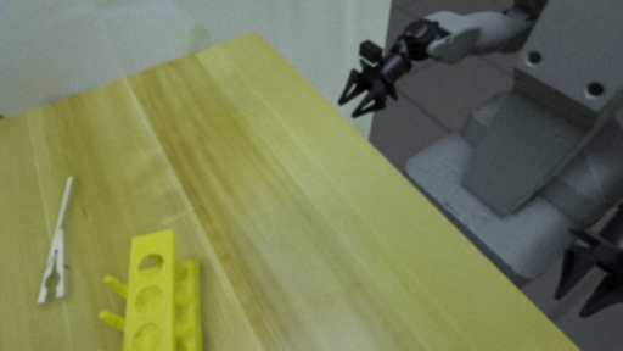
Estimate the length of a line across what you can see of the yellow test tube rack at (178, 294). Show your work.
True size ≈ 8.5 cm
Opposite edges: (114, 290), (200, 290)
Apparent size = 200 − 114 = 86 px
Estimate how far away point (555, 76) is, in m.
0.627
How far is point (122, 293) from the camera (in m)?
0.323
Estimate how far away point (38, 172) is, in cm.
48.6
